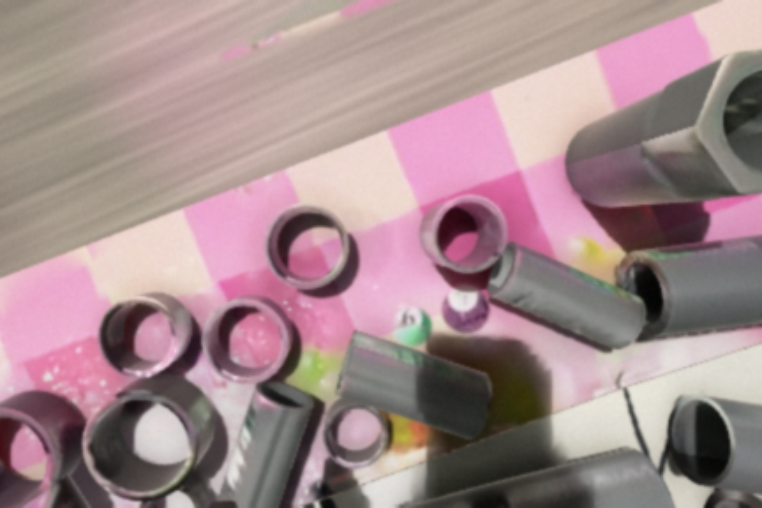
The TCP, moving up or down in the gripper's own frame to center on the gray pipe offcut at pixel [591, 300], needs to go 21 millimetres up.
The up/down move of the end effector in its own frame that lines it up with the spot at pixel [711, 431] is 30 millimetres down.
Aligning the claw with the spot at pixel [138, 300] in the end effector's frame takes 68 millimetres left and 18 millimetres up.
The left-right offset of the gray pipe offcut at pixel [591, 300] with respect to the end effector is 73 millimetres right.
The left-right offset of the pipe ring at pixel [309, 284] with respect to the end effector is 14 millimetres left.
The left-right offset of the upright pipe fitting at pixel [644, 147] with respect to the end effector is 73 millimetres right.
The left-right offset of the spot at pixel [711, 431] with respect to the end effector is 125 millimetres right.
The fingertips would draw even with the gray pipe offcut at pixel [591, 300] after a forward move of 61 millimetres.
